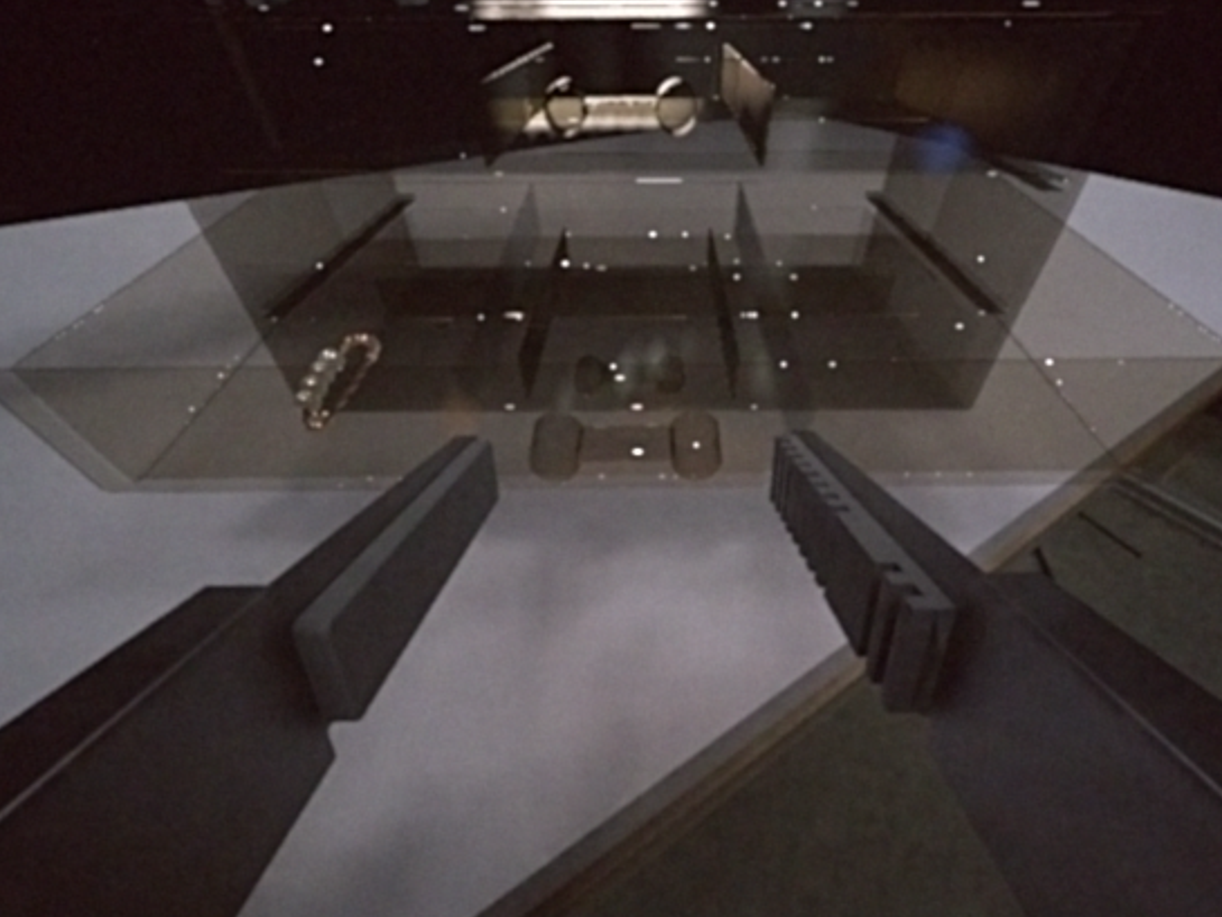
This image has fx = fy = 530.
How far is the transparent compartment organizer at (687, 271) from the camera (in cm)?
14.3
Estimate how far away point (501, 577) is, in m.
0.136
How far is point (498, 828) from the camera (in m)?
0.096
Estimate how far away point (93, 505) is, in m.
0.155
